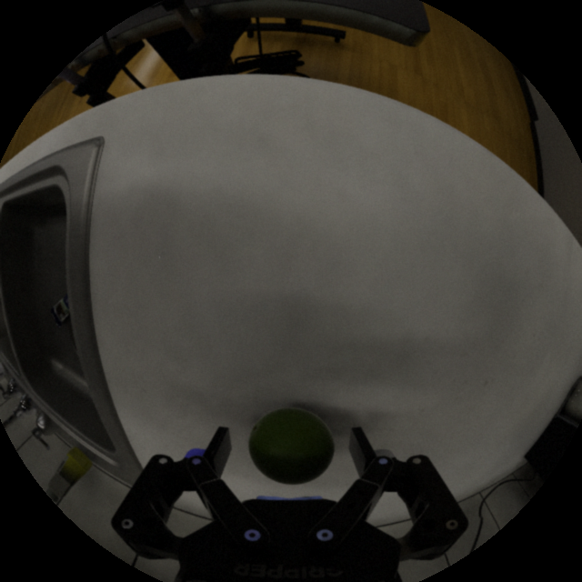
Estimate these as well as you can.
Which one is closer to the lens, the green fruit near (292, 454) or the surface at (169, 80), in this image? Tell me briefly. The green fruit near (292, 454) is closest.
Looking from the camera, how much further away is the snack bar near (61, 306) than the surface at (399, 485) (centimetres)? Tell me briefly. The snack bar near (61, 306) is 19.0 cm farther back.
How far off is the surface at (100, 137) from whoever took this picture (centimetres)? Tell me briefly. Its depth is about 10.4 cm.
